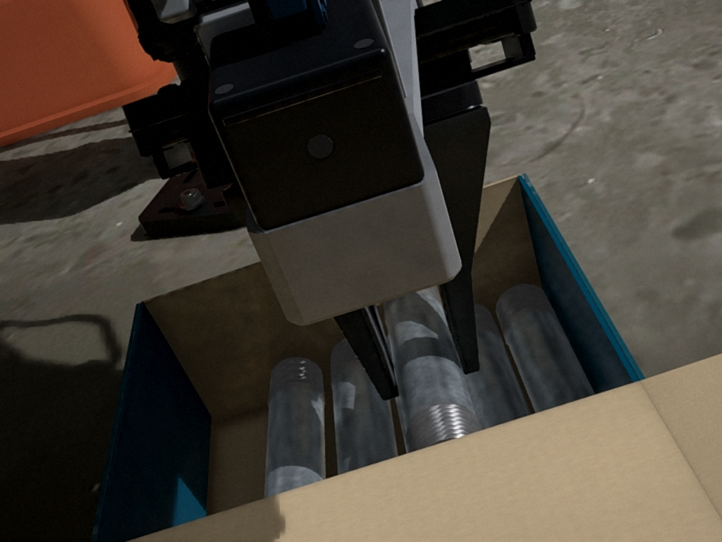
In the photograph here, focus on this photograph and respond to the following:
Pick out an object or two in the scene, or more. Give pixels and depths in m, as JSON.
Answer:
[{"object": "silver pipe", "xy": [554, 363], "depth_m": 0.275}]

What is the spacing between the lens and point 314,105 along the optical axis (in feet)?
0.439

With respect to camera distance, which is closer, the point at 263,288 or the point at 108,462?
the point at 108,462

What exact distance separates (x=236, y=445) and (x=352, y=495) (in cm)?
12.7

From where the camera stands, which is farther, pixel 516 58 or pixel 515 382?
pixel 515 382

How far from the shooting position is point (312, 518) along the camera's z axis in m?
0.200

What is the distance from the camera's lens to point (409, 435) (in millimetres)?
228

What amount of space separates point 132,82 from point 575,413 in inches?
21.67

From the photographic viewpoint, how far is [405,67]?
176 mm

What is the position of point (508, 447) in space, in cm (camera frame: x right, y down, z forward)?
(3.3, 3.9, 19.9)

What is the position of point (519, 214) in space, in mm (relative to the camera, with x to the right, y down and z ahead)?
(54, -19, 300)

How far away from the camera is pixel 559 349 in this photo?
0.919ft

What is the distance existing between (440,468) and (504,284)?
126 millimetres

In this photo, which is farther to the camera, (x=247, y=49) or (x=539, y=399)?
(x=539, y=399)

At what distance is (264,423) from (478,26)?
0.172m

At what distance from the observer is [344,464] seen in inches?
10.65

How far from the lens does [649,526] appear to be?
0.170 m

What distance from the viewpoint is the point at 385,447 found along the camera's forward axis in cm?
27.3
